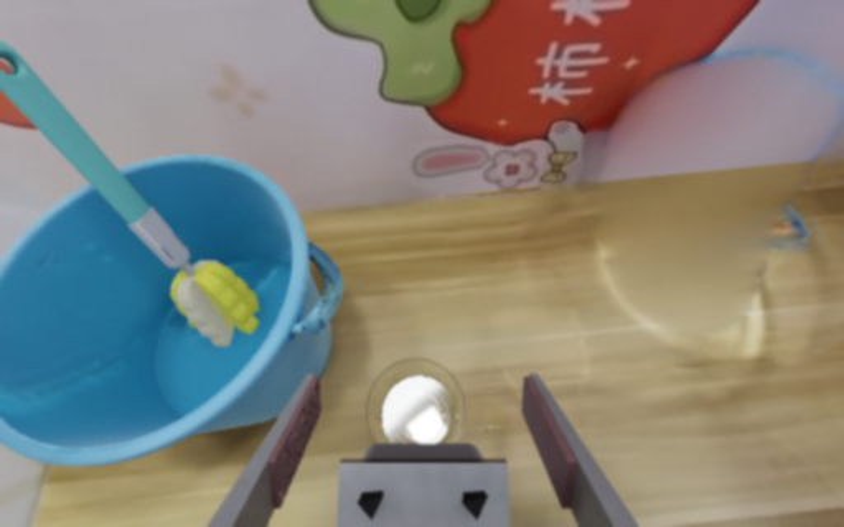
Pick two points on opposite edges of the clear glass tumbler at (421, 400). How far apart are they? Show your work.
Physical span: about 7.6 cm
Endpoints: (368, 400), (464, 400)
Apparent span = 464 - 368 = 96 px
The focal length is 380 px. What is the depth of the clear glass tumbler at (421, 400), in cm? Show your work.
Depth = focal length * physical span / apparent span = 380 * 7.6 / 96 = 30.1 cm
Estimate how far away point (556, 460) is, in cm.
13.3
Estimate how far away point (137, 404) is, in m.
0.299
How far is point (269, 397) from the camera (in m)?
0.277
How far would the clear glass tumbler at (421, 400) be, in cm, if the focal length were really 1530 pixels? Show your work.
Depth = focal length * physical span / apparent span = 1530 * 7.6 / 96 = 121.1 cm
